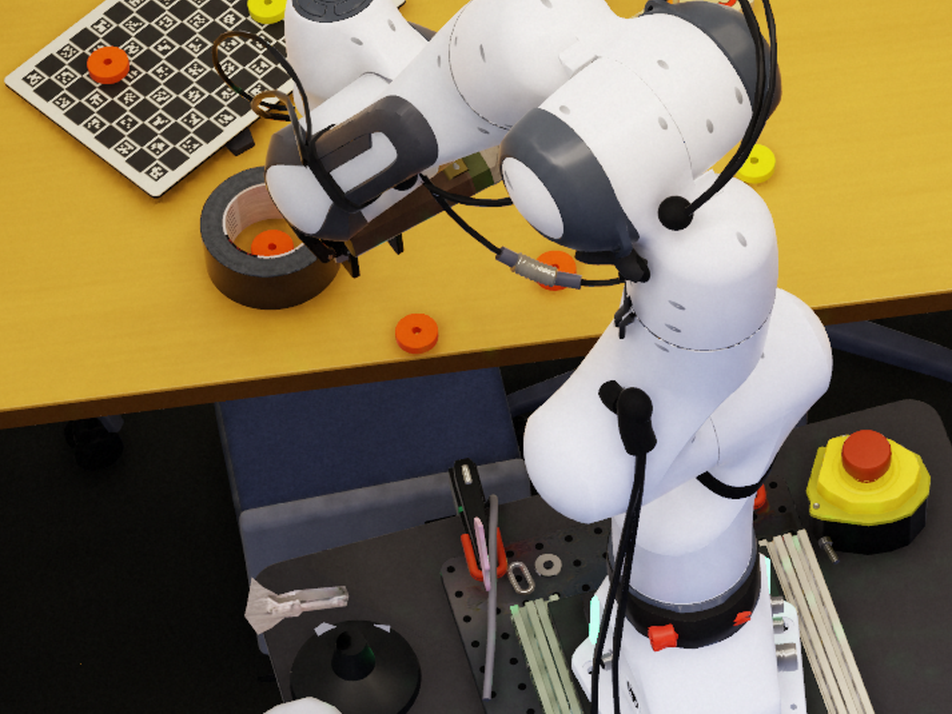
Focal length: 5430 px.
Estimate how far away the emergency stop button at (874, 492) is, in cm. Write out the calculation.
True size ≈ 9.9 cm
Edges: (807, 486), (927, 498)
Apparent size = √((927 − 807)² + (498 − 486)²) = 121 px
Depth = focal length × true size / apparent size = 5430 × 9.9 / 121 = 444.3 cm
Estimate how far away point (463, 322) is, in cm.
455.6
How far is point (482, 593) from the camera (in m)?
4.47
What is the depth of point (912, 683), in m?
4.43
